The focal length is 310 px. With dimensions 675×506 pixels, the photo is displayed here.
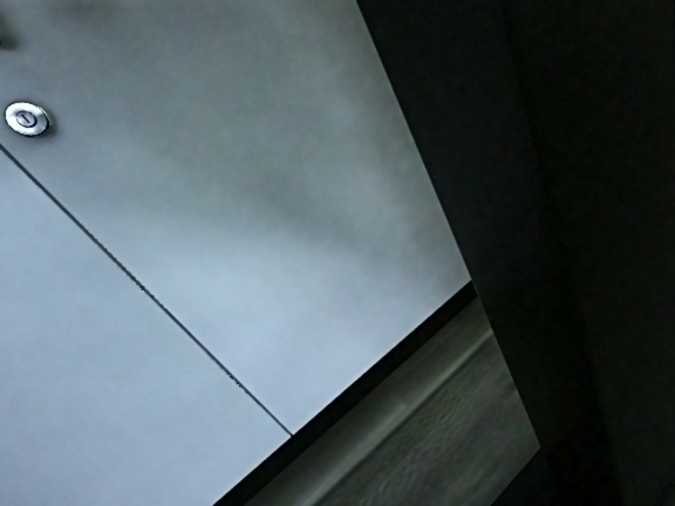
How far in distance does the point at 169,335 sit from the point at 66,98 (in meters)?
0.200

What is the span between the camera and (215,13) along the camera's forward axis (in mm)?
251

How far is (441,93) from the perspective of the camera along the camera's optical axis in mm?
100

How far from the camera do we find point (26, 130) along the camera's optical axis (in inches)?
8.72

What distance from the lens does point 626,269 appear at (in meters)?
0.116

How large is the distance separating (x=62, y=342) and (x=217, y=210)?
0.162 meters

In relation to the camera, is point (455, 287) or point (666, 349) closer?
point (666, 349)

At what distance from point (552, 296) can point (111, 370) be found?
1.097 ft

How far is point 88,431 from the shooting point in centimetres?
28.1

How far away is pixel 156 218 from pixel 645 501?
393 mm

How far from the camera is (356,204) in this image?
1.087 feet

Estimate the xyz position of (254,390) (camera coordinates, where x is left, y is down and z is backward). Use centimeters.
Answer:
(8.7, 14.7, -33.3)

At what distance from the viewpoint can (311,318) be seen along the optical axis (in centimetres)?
33.9

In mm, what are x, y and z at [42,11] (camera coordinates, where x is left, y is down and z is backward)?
(197, -163, -216)

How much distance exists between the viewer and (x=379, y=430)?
0.433 m

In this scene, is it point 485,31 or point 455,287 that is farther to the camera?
point 455,287

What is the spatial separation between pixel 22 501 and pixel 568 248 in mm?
441

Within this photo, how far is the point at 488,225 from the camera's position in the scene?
0.120 metres

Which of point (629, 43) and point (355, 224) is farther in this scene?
point (355, 224)

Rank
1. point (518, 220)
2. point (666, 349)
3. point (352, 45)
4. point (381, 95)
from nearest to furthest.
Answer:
point (518, 220) < point (666, 349) < point (352, 45) < point (381, 95)

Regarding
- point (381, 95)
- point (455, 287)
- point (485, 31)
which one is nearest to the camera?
point (485, 31)

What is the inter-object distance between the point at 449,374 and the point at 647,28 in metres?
0.438

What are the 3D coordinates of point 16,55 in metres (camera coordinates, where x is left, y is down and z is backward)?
(0.214, -0.132, -0.216)
